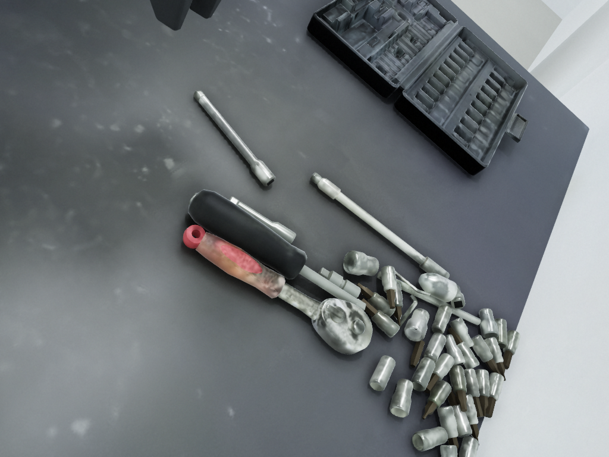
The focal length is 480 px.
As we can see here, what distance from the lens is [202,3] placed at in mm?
256

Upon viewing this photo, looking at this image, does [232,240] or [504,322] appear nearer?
[232,240]

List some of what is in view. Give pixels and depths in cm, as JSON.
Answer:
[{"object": "socket", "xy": [426, 370], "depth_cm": 34.6}, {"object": "black handled driver", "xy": [219, 217], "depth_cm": 31.7}, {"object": "black tool case", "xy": [439, 79], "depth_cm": 56.3}]

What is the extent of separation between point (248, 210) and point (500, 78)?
44.3 centimetres

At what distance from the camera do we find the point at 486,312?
15.94 inches

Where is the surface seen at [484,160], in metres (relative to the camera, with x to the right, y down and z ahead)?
(0.191, -0.072, 0.511)

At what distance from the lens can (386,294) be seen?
1.187 ft

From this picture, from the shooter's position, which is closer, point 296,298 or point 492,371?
point 296,298

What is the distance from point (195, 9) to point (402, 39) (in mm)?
365

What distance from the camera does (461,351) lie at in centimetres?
37.0

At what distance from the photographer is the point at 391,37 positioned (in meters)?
0.536

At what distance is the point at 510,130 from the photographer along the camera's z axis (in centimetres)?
55.4

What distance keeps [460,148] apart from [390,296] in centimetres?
21.2

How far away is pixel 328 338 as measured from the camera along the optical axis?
0.327 meters

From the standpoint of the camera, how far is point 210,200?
12.50 inches

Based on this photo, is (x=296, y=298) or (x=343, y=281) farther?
(x=343, y=281)

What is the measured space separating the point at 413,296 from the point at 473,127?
0.248 metres

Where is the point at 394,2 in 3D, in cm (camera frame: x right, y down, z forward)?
(11.0, -27.9, 59.5)
